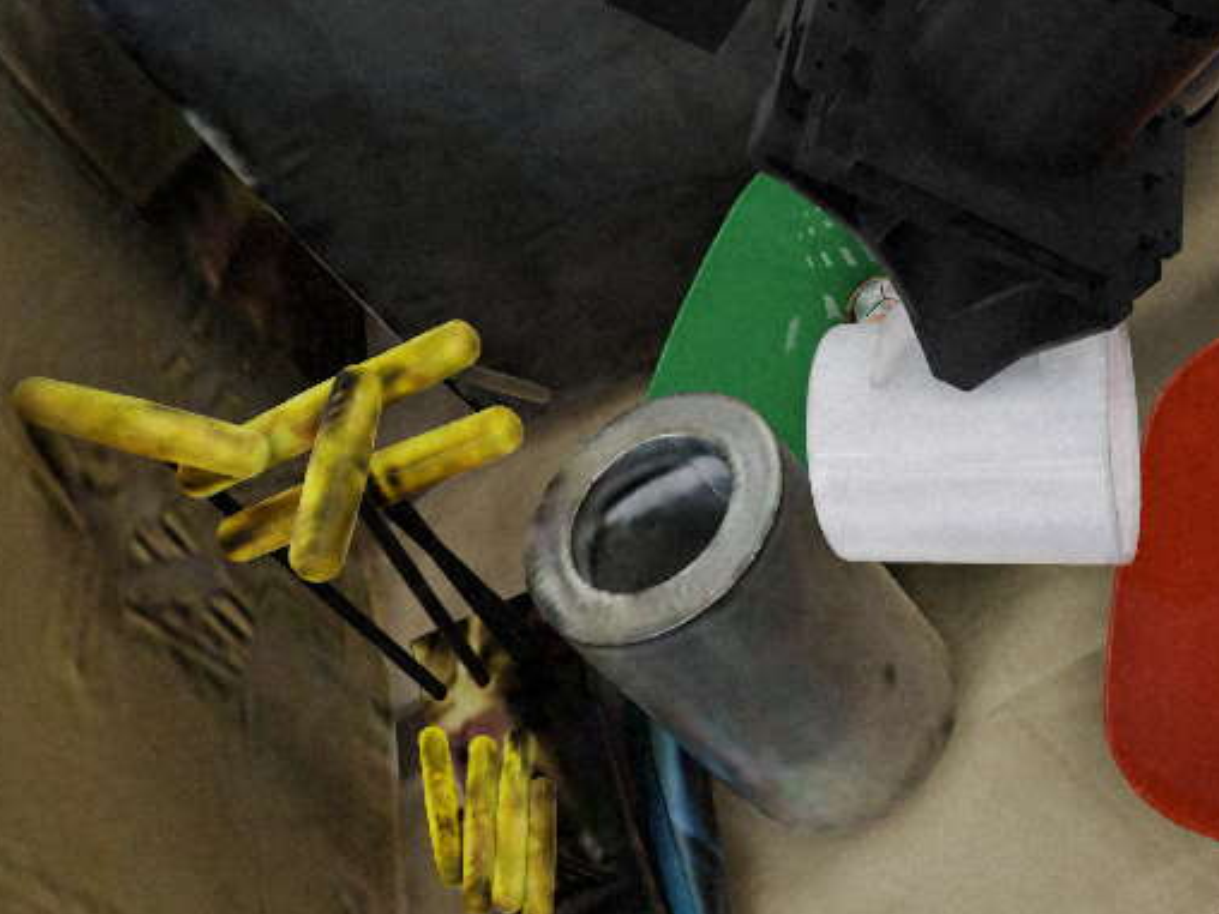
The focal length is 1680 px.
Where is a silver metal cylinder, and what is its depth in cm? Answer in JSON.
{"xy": [649, 598], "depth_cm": 55.9}
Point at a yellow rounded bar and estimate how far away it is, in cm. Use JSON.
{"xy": [502, 430], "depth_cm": 60.8}
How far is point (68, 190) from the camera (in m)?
0.78
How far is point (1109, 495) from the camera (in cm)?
46.3
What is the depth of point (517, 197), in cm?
79.3
